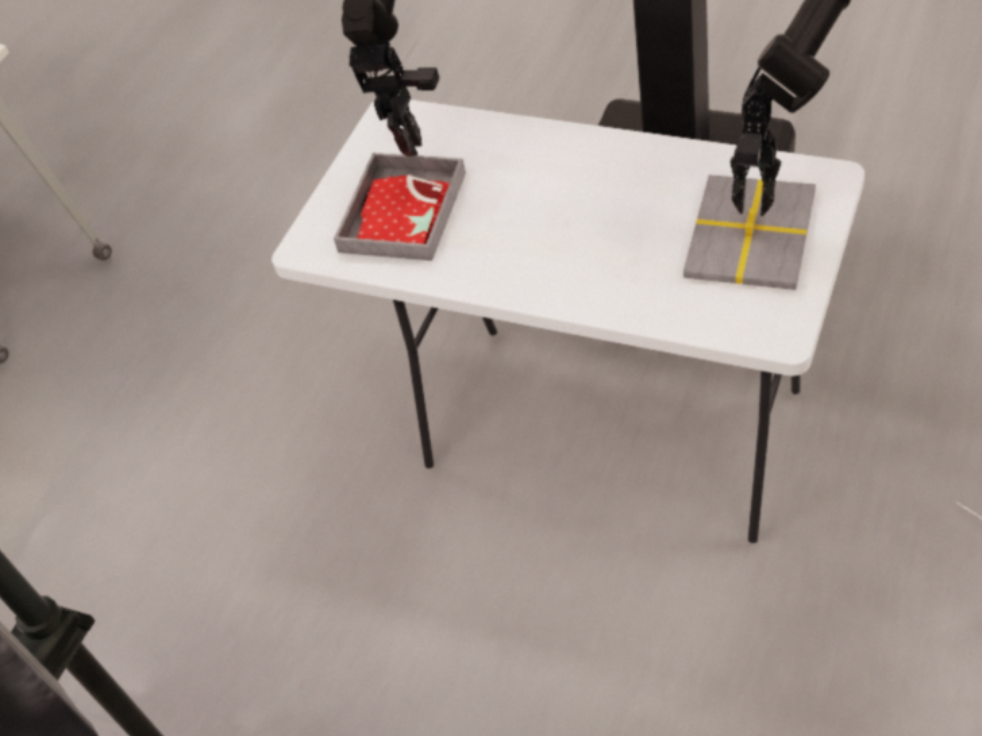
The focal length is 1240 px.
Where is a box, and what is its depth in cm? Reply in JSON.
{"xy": [342, 238], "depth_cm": 271.0}
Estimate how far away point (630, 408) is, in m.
3.328
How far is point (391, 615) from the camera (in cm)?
302.9
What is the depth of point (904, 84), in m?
3.994
